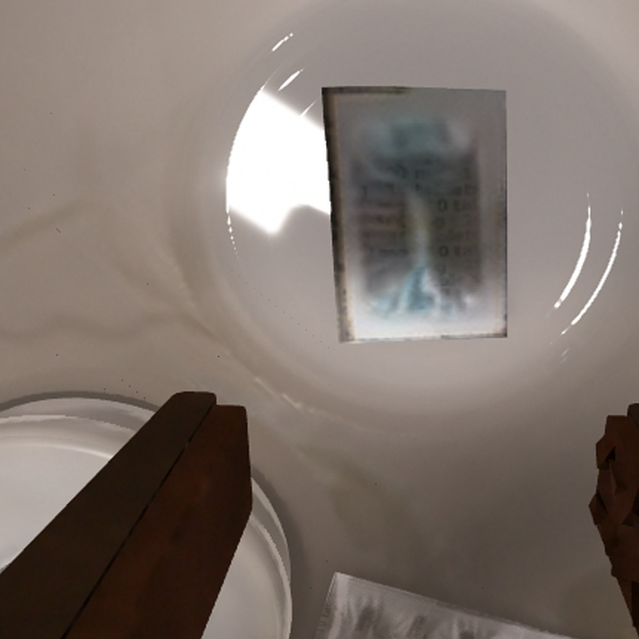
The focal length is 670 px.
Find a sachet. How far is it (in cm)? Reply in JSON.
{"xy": [429, 261], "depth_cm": 13.2}
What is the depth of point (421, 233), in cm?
13.0
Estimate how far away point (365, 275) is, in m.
0.134
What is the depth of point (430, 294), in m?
0.134
